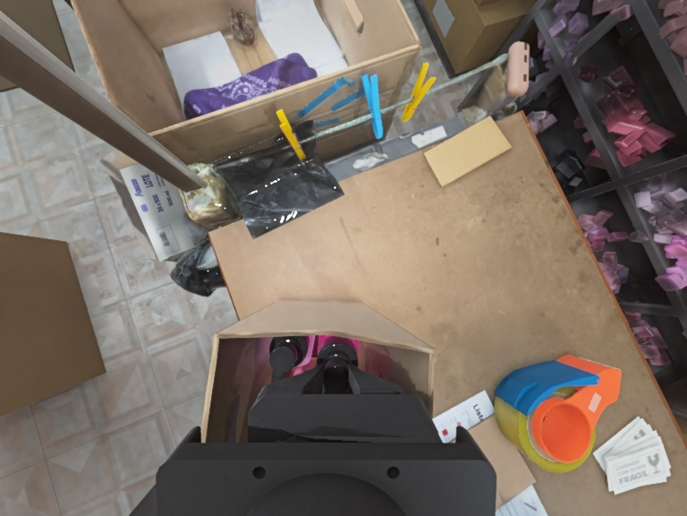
**Question:** Compared with the blue clothespin at (374, 106), is pixel (605, 74) closer to the camera?
a: No b: Yes
**Answer:** a

**Question:** Is it pixel (532, 326) or pixel (519, 425) that's farther from the camera?
a: pixel (532, 326) b: pixel (519, 425)
**Answer:** a

**Question:** I want to know how far the beige rectangular card at (445, 168) is from the camera.
a: 744 mm b: 380 mm
**Answer:** b

**Question:** How far does pixel (387, 104) lie from the point of view of this shot?
a: 261 mm b: 415 mm
**Answer:** b

